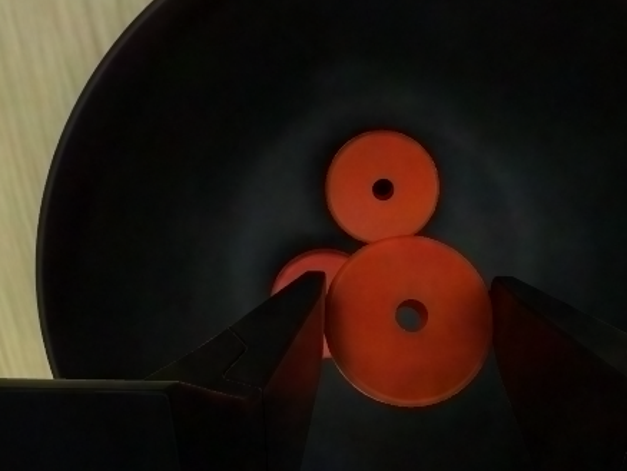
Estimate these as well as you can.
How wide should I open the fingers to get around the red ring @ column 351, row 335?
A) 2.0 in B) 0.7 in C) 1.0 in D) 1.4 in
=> D
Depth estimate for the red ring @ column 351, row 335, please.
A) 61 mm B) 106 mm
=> B
